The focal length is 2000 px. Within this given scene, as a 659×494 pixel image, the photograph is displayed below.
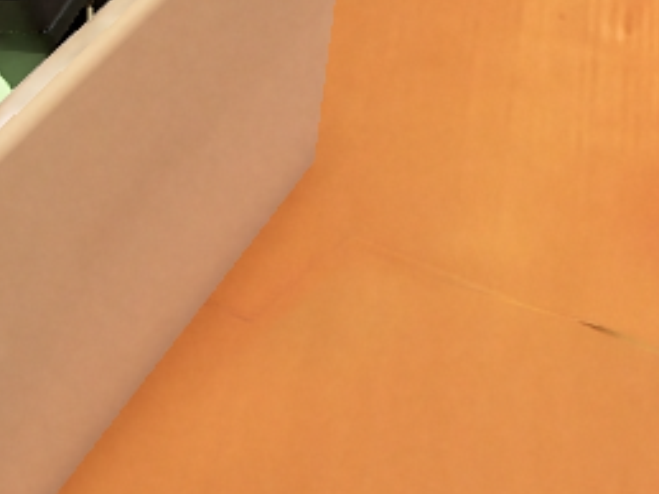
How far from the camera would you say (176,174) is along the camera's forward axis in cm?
47.1

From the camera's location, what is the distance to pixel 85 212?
425 millimetres

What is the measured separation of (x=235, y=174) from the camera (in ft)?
1.69

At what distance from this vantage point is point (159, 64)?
438 mm

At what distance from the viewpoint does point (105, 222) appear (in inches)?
17.23

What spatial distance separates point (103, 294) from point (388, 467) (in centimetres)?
8.6

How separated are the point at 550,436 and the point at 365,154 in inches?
4.88

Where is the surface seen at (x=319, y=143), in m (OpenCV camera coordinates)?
(-0.003, -0.030, 0.591)

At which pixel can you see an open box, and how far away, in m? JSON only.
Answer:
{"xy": [62, 230], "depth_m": 0.416}

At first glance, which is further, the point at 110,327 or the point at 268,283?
the point at 268,283

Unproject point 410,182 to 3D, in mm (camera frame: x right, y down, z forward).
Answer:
(24, -19, 581)

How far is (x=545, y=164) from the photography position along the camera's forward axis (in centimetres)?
59.7

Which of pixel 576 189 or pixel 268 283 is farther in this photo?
pixel 576 189

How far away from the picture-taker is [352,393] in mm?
506

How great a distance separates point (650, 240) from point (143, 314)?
0.544ft

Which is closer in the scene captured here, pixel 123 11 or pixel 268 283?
pixel 123 11

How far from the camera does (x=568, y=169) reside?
1.957 feet

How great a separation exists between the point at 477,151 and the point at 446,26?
0.07m
